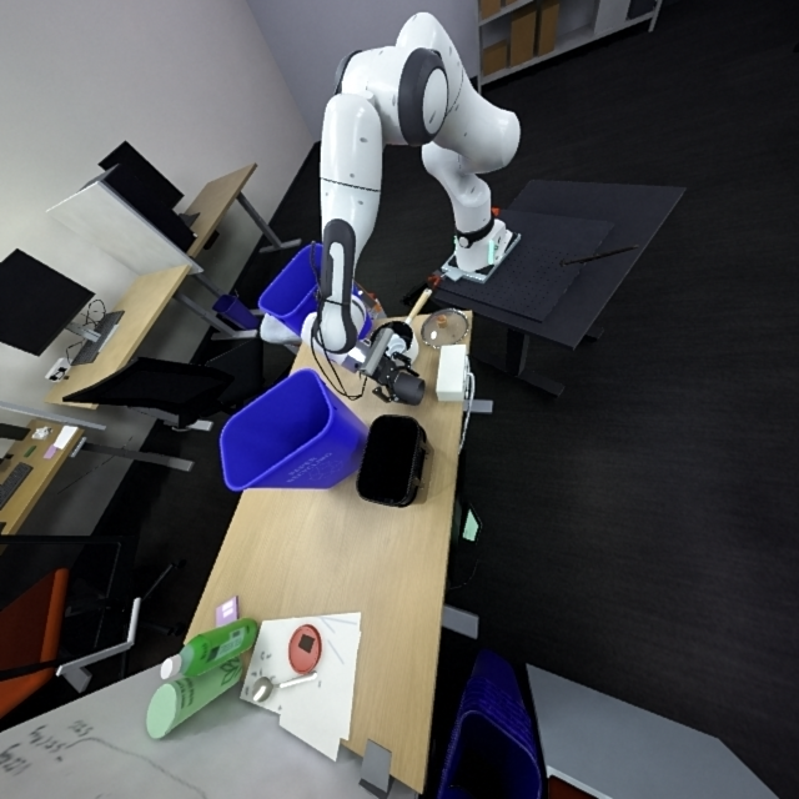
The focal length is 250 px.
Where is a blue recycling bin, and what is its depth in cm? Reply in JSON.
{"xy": [296, 443], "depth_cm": 79.9}
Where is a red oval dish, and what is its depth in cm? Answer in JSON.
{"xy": [307, 637], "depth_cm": 63.7}
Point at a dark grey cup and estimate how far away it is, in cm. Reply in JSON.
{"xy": [408, 385], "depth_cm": 75.3}
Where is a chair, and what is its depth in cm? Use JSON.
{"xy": [39, 641], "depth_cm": 111.2}
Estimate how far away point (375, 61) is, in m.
0.40
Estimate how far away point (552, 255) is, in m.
0.88
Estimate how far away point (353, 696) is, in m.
0.57
